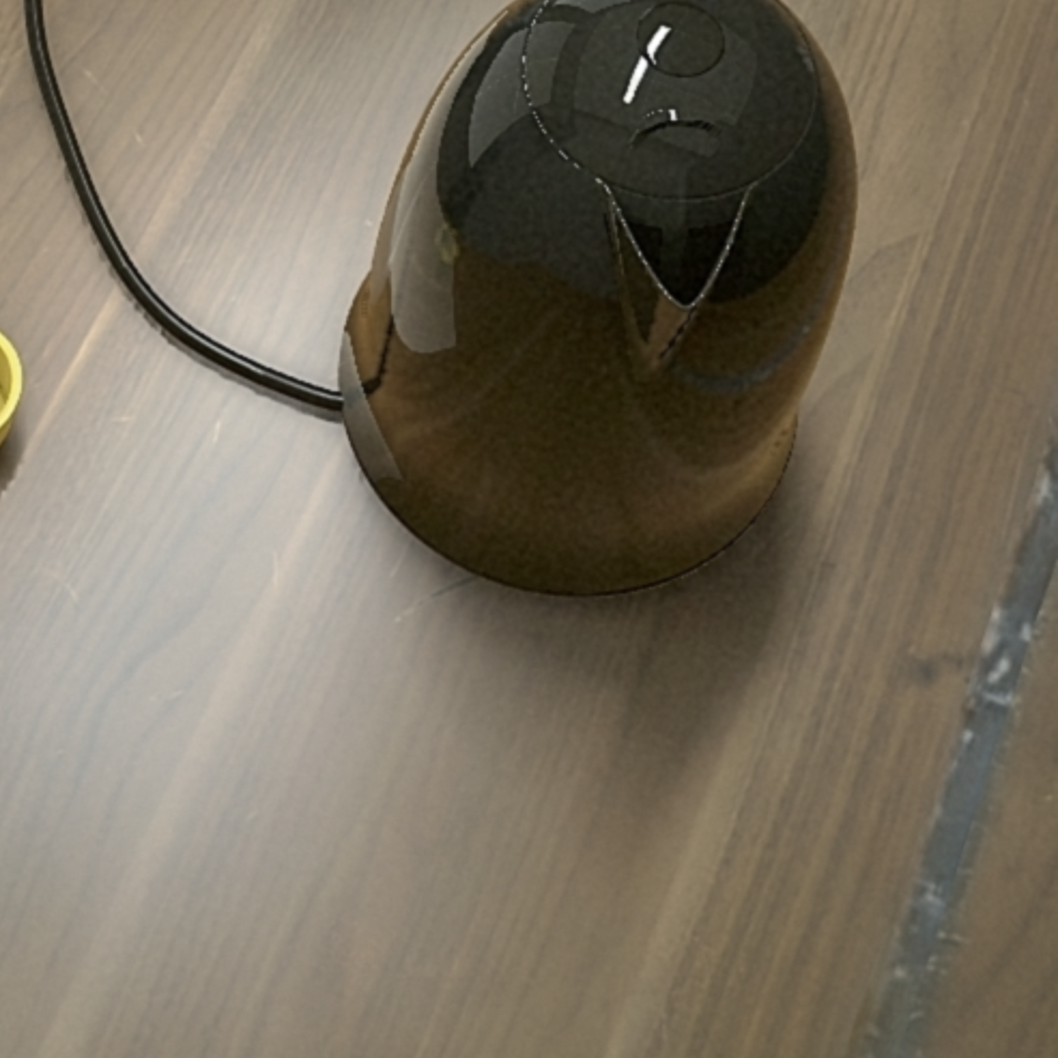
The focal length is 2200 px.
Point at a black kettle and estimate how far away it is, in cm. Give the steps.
Position in the image: (656, 332)
Edge pixels: (410, 141), (840, 291)
Apparent size = sqrt((840 - 410)**2 + (291 - 141)**2) = 455 px
Physical size ~ 14.2 cm
Distance = focal length * physical size / apparent size = 2200 * 14.2 / 455 = 68.7 cm
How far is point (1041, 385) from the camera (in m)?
0.847
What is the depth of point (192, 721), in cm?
79.2
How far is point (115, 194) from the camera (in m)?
0.880
